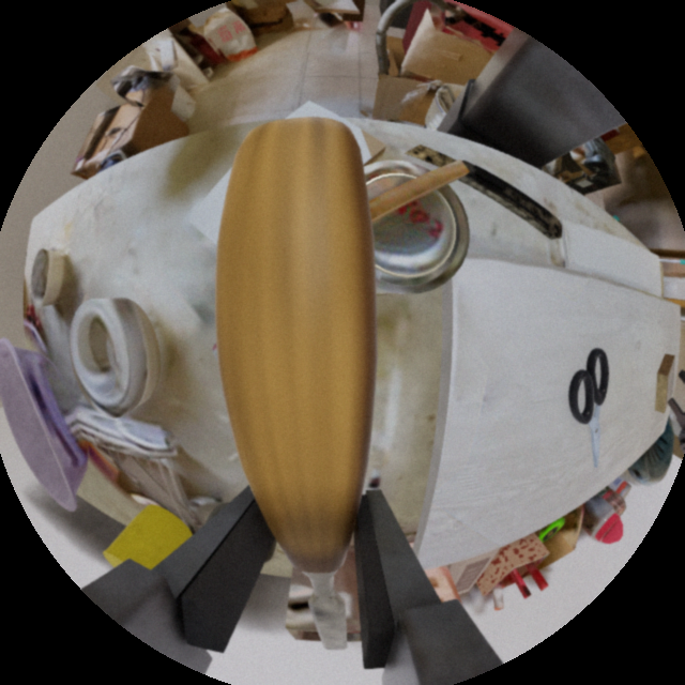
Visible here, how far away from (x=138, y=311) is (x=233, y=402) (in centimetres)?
23.9

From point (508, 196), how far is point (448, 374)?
18.6 centimetres

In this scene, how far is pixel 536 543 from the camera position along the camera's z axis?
0.658 feet

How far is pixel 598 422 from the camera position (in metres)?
0.173

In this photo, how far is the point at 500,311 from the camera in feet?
0.516

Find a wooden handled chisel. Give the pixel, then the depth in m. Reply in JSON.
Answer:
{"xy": [278, 292], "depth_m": 0.032}

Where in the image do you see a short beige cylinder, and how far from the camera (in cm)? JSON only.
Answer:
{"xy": [69, 282], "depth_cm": 17.5}

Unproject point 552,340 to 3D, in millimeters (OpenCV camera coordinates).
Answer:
(183, -1, 161)

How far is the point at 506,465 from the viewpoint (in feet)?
0.557

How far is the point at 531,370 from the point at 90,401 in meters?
0.431

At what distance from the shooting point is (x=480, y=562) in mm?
201

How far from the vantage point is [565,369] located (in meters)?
0.164

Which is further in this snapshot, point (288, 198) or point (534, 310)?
point (534, 310)

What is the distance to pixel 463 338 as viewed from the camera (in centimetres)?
15.8

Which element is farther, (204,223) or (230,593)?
(204,223)

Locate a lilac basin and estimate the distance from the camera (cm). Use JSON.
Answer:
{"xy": [69, 405], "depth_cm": 18.7}

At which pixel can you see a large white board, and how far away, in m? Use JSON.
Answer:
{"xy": [557, 314], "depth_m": 0.159}

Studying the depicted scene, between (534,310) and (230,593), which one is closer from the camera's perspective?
(230,593)

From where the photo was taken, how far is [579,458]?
17.6 centimetres

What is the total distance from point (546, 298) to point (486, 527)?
232 mm

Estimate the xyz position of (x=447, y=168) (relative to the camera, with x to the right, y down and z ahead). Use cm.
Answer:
(5.2, -8.5, 9.3)
